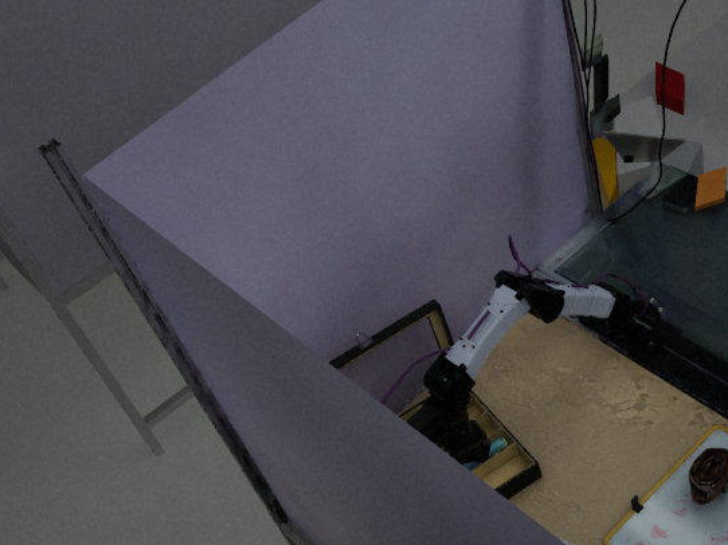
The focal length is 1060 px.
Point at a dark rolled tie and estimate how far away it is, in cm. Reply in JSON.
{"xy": [711, 473], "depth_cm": 202.1}
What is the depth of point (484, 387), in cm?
234.3
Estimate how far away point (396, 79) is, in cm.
195.8
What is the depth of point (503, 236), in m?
2.403
